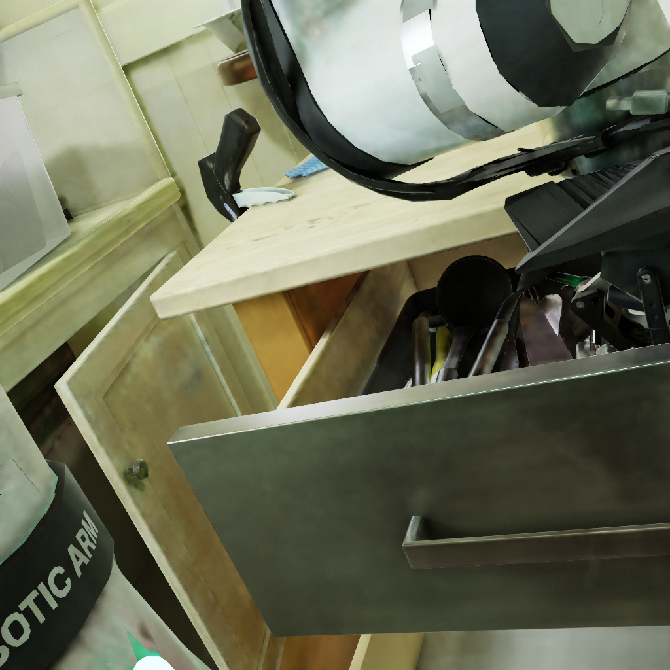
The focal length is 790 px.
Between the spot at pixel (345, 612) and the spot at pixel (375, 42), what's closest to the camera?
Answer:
I'd say the spot at pixel (375, 42).
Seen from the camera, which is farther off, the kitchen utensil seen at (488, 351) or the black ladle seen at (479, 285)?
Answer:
The black ladle is further away.
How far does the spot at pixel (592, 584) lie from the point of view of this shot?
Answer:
Estimated at 494 millimetres.
